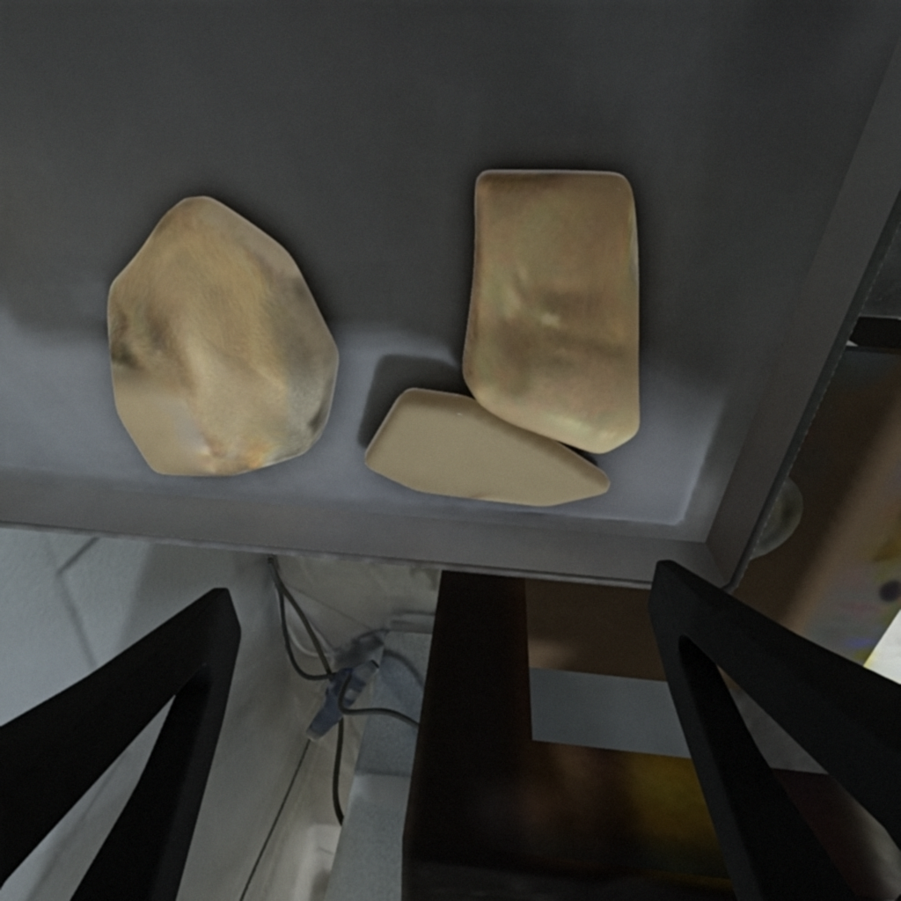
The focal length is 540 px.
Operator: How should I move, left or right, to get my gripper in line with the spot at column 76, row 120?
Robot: Left
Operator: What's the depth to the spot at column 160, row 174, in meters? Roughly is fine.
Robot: Around 0.15m
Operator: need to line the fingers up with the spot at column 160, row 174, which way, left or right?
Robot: Left
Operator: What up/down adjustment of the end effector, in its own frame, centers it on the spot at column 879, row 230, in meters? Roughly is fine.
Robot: Up 0.07m
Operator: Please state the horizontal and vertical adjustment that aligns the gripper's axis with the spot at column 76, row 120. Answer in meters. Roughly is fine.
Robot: Left 0.10m and up 0.09m
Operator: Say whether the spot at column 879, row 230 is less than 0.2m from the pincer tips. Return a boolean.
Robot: True
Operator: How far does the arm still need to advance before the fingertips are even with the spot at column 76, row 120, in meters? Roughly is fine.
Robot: Around 0.09m
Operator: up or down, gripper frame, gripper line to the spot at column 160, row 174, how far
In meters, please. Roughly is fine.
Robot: Up 0.08m
